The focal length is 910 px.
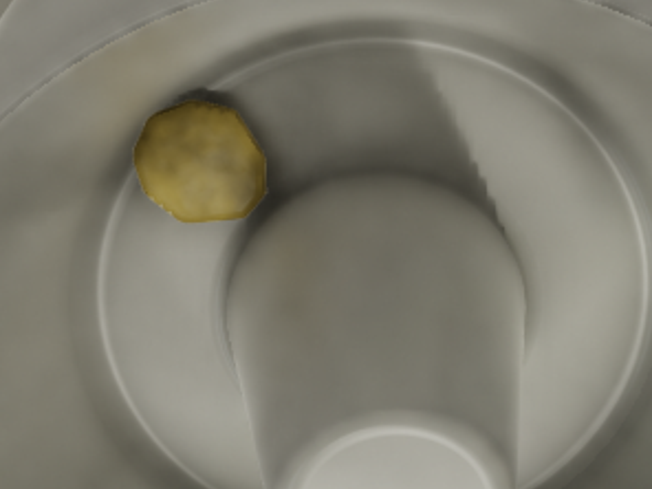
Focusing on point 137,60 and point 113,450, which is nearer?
point 137,60

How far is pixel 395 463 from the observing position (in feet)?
0.474

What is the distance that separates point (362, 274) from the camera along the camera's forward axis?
170mm

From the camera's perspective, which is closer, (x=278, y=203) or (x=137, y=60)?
(x=137, y=60)

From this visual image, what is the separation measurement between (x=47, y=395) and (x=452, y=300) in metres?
0.095

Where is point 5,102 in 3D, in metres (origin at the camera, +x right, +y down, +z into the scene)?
(-0.044, -0.020, 0.127)

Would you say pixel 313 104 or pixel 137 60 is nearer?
pixel 137 60

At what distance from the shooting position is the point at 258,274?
19.2cm

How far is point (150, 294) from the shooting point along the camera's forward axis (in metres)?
0.214

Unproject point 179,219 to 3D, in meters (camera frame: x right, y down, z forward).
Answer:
(-0.032, -0.006, 0.202)

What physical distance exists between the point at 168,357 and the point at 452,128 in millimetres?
87

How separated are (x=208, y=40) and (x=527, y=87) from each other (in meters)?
0.072

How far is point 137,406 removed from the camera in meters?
0.226

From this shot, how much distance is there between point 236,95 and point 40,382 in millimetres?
75

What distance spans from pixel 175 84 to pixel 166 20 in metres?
0.060

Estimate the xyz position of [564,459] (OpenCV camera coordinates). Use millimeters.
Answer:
(61, 55, 231)

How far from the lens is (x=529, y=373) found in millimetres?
221

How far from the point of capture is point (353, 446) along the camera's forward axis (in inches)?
5.62

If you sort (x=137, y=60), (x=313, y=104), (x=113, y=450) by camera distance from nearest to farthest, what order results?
(x=137, y=60)
(x=313, y=104)
(x=113, y=450)

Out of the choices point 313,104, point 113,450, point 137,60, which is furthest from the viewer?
point 113,450

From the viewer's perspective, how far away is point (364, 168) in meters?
0.201

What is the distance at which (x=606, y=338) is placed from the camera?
0.713 feet

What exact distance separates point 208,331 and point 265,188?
0.132 feet
